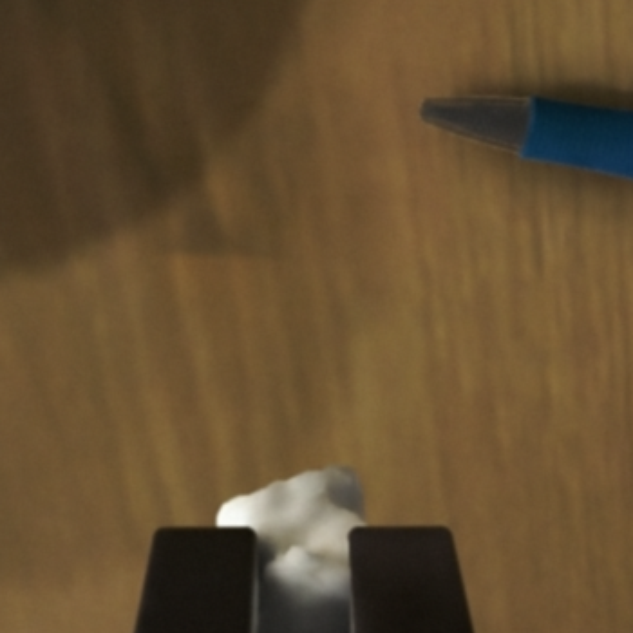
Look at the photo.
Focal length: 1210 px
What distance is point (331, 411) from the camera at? 213 millimetres
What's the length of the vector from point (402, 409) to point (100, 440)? 53 millimetres
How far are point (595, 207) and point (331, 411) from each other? 57 millimetres
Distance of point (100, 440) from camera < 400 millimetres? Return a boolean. true
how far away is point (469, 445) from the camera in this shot 215 millimetres
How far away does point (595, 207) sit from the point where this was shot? 204 millimetres
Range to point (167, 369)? 210 millimetres
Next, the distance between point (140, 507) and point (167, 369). 26 millimetres
